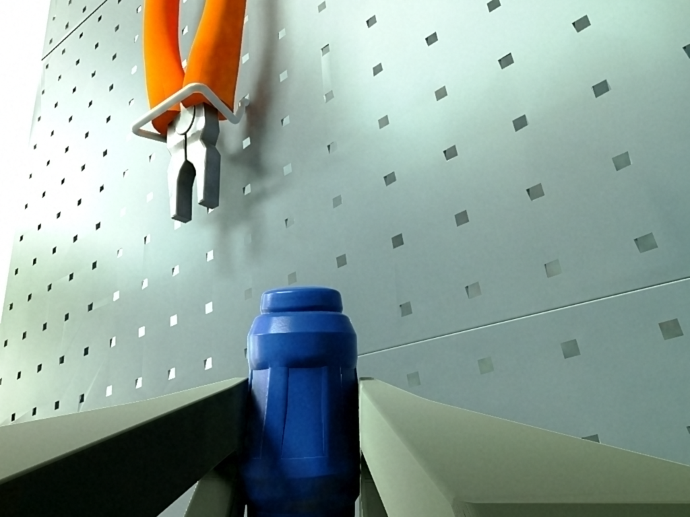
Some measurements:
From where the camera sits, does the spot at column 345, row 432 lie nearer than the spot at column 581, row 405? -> Yes.
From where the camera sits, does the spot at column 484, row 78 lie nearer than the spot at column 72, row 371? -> Yes.
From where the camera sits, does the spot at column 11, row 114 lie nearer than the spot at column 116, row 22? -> No.
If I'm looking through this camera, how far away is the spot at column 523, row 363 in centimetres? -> 16.0 cm.
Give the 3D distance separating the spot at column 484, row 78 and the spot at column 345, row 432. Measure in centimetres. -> 14.0 cm.
